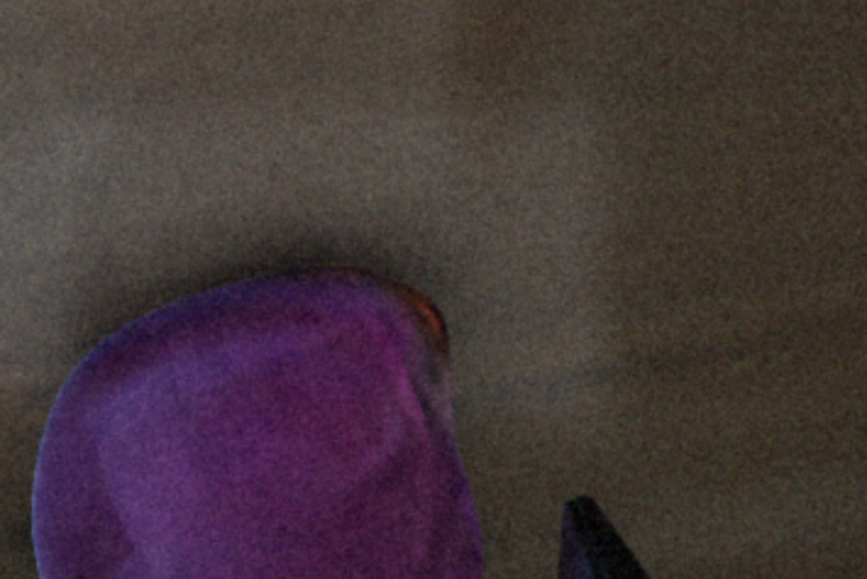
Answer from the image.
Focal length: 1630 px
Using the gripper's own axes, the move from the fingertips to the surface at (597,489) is 5 centimeters right, 2 centimeters down and 4 centimeters forward.
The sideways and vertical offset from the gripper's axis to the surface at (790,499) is 8 centimeters right and 2 centimeters down.
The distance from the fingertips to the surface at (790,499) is 9 centimeters.
